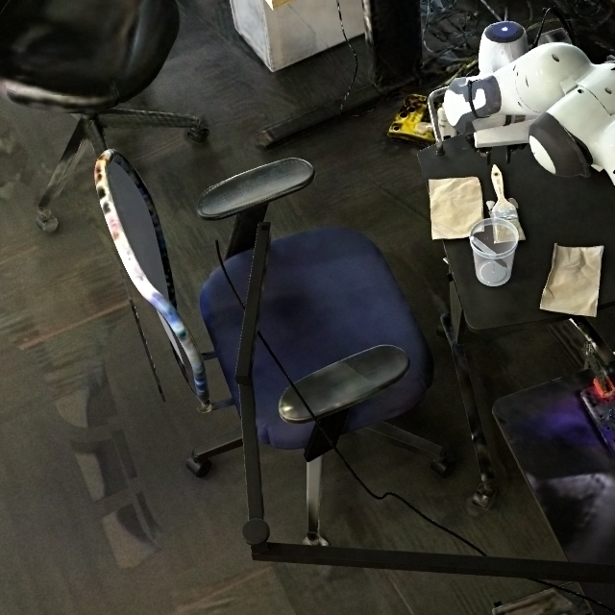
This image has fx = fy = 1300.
Looking through the camera, the surface at (492, 136) is about 2.40 m away.
distance from the surface at (361, 229) to the tan napkin at pixel (564, 283) is roughly 1.15 m
Depth-wise, the surface at (361, 229) exceeds the paint brush at pixel (502, 211) by 0.97 m.
Measured from the camera, the farther of the tan napkin at pixel (564, 283) and the surface at (37, 161) is the surface at (37, 161).
Seen from the camera, of the surface at (572, 271) and the surface at (5, 401) the further one is the surface at (5, 401).
